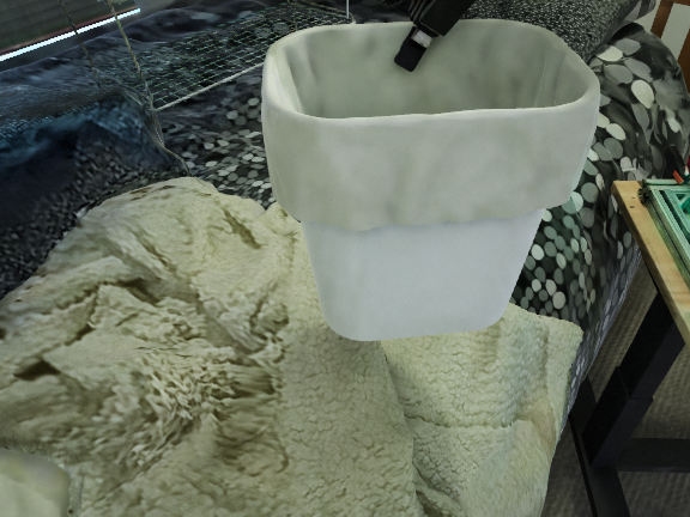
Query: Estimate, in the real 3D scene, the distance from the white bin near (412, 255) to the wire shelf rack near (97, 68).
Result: roughly 96.0 cm
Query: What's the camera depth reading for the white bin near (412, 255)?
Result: roughly 48.3 cm
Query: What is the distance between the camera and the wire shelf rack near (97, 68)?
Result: roughly 115.0 cm
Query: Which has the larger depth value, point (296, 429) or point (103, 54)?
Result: point (103, 54)
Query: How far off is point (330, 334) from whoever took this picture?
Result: roughly 70.1 cm
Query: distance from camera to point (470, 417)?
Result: roughly 75.4 cm
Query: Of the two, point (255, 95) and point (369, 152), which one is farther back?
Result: point (255, 95)
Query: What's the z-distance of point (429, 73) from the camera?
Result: roughly 52.7 cm
